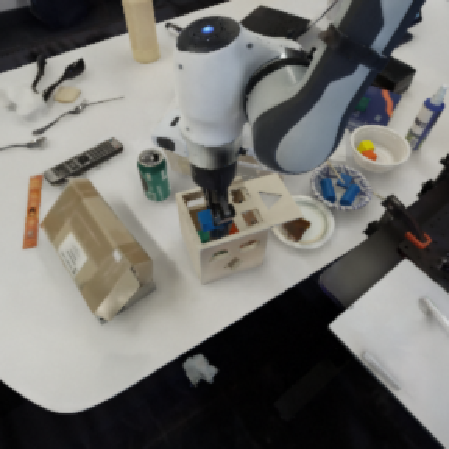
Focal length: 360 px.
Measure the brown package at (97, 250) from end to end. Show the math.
Actual size ≈ 27.3 cm
Edges: (59, 195), (134, 303)
Apparent size = √((134 − 59)² + (303 − 195)²) = 131 px
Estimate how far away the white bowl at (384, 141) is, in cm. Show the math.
Actual size ≈ 14.1 cm
Edges: (354, 158), (400, 135)
Apparent size = √((400 − 354)² + (158 − 135)²) = 51 px
Depth = focal length × actual size / apparent size = 360 × 14.1 / 51 = 99.5 cm
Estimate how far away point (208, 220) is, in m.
0.661
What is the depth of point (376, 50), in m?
0.320
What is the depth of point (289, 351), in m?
1.403
